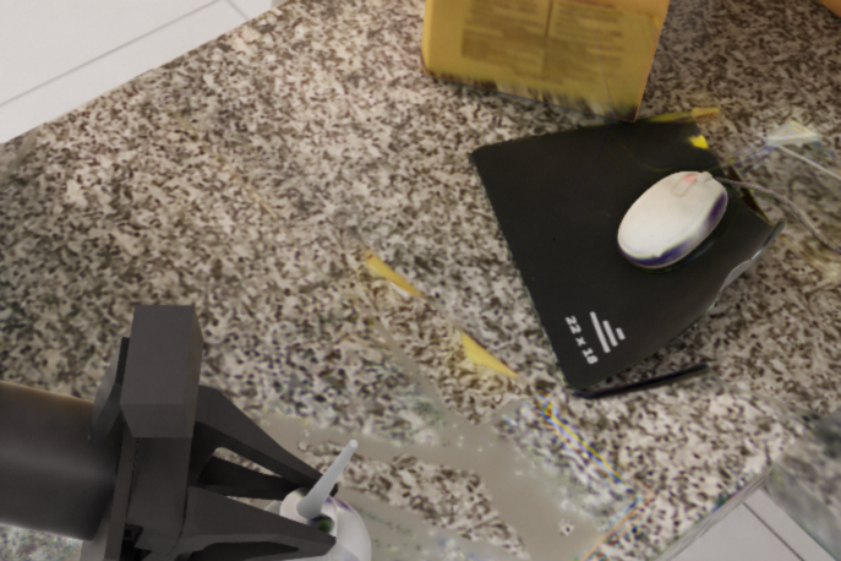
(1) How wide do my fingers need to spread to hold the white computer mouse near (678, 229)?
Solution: Roughly 2.0 in
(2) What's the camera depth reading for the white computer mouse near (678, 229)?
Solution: Roughly 34.1 in
